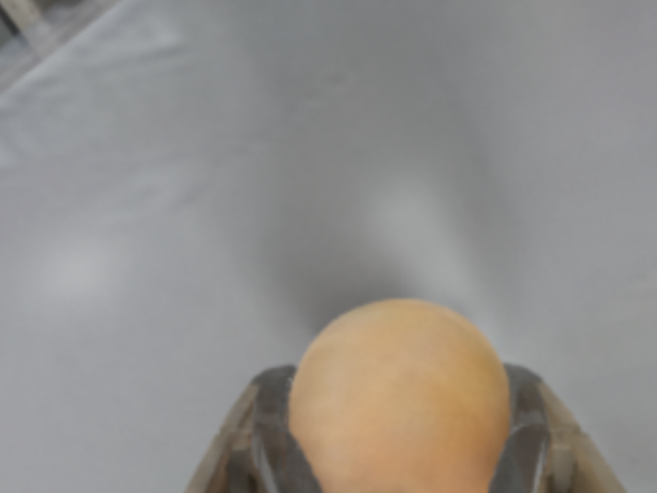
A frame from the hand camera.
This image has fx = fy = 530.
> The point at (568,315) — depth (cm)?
19 centimetres
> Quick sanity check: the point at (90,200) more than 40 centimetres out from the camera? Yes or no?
No
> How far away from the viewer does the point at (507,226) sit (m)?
0.18 metres
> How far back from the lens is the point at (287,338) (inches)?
8 inches
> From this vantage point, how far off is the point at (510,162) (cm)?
17 centimetres
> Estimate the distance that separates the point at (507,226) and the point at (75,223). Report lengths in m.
0.16 metres
